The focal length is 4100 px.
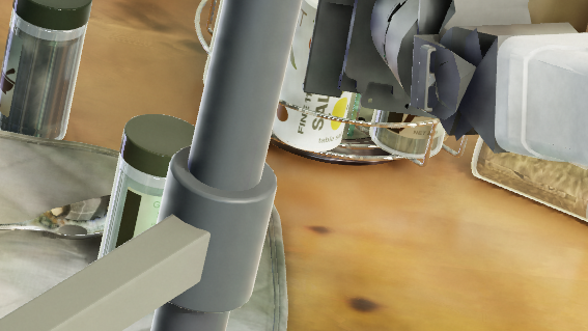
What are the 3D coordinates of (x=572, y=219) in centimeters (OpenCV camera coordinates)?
(16.2, 3.1, 238.6)

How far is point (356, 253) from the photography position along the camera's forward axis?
2.30 metres

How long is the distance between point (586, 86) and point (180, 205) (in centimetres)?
33.8

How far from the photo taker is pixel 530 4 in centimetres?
257.2

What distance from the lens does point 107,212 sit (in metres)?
2.25

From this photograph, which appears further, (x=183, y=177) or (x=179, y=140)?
(x=179, y=140)

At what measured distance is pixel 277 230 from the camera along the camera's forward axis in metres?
2.29

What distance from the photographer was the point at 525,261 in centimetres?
233.3

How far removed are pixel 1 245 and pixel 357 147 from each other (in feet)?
0.85

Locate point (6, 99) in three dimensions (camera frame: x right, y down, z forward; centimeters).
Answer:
(-16.3, -3.8, 232.4)

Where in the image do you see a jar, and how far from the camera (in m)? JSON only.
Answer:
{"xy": [44, 88], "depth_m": 2.313}

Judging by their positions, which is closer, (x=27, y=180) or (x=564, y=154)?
(x=564, y=154)

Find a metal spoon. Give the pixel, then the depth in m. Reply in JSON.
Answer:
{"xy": [94, 208], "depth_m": 2.255}

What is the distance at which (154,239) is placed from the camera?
161.5cm

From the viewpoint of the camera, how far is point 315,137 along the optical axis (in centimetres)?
235.1

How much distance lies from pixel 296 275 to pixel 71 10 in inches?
7.65

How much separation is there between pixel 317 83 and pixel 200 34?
0.22 metres

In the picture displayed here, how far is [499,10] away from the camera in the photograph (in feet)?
6.68

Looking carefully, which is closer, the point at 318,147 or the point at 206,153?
the point at 206,153
